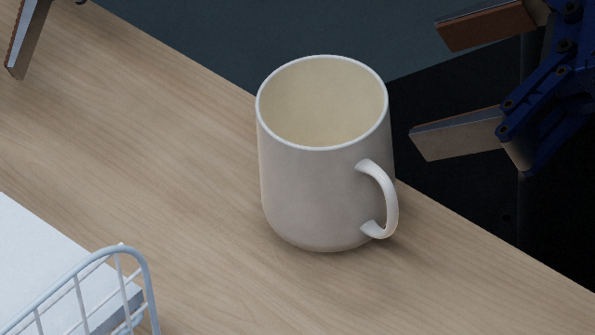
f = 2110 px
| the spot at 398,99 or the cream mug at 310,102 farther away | spot at 398,99 |
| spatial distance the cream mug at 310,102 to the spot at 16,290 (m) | 0.3 |
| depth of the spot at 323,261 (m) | 1.3 |
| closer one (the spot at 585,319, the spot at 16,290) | spot at 16,290 |
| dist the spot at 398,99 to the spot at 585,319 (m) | 0.5 |
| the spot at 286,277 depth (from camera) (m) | 1.3 |
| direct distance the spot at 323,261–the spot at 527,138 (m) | 0.2 |
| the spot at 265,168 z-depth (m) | 1.2 |
